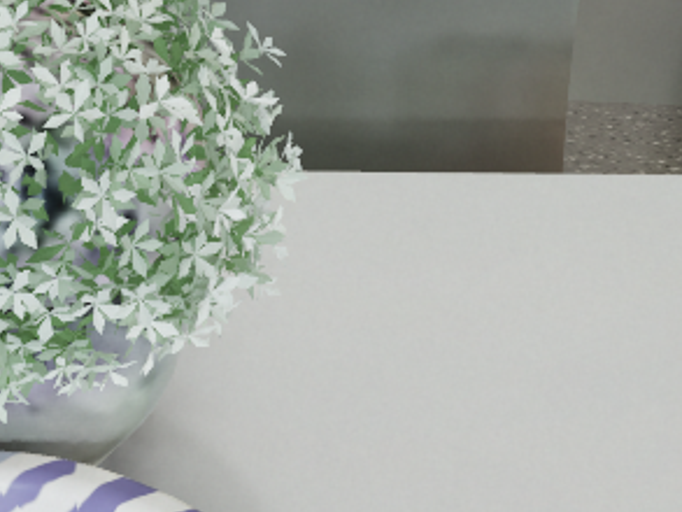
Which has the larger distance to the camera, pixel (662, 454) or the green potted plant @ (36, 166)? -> pixel (662, 454)
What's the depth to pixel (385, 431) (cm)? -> 35 cm
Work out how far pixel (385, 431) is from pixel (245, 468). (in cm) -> 4 cm
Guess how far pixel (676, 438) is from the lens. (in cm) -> 37 cm
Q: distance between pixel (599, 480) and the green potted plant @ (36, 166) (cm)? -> 18 cm
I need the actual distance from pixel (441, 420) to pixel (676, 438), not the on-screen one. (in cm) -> 6 cm
